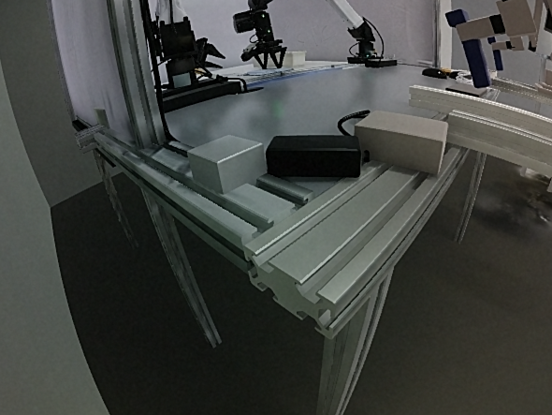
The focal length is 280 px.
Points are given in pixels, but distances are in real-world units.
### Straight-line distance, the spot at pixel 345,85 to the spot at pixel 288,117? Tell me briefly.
Close to 27.4 cm.

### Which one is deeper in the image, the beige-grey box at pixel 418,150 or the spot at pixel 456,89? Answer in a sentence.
The spot at pixel 456,89 is further away.

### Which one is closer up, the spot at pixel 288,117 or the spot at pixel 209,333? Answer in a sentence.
Pretty sure it's the spot at pixel 288,117.

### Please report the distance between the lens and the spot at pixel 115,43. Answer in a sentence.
The camera is 23.6 cm from the spot at pixel 115,43.

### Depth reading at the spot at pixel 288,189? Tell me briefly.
Around 18.1 cm.

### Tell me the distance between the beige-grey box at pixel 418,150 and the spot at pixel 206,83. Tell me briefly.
Around 50.0 cm, point to point.

